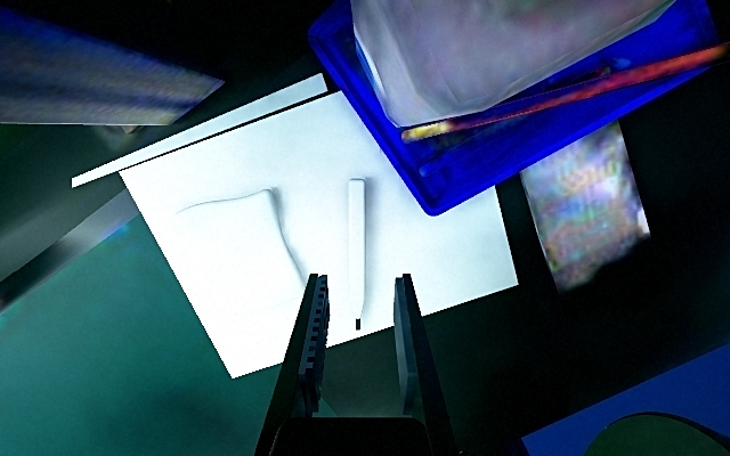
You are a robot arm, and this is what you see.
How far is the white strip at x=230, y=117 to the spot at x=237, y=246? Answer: 0.073 metres
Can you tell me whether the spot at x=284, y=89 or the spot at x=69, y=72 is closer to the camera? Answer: the spot at x=69, y=72
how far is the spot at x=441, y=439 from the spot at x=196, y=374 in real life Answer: 0.210 metres
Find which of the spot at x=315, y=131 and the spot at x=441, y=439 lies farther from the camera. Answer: the spot at x=315, y=131
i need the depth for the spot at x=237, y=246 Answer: 0.189 metres
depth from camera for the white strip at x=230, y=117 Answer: 0.174 metres
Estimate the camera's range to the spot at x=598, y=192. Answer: 0.185 metres
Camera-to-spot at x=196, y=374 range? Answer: 0.228 metres
